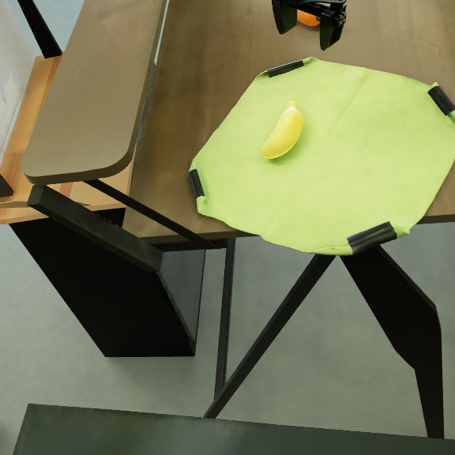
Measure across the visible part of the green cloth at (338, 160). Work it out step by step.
Actual size ≈ 29.4 cm
Edges: (211, 134), (443, 182)
Size in pixels = √((443 − 211)² + (182 − 134)²) = 237 px
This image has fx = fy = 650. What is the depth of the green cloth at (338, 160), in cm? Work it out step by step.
Distance from the camera = focal length × actual size / size in pixels = 650 × 29.4 / 237 = 80.6 cm
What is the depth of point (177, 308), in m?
1.356
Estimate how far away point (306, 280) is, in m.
0.878
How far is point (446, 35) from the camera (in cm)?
86.0
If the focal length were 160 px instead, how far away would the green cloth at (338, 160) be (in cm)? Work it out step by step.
Distance from the camera = focal length × actual size / size in pixels = 160 × 29.4 / 237 = 19.8 cm
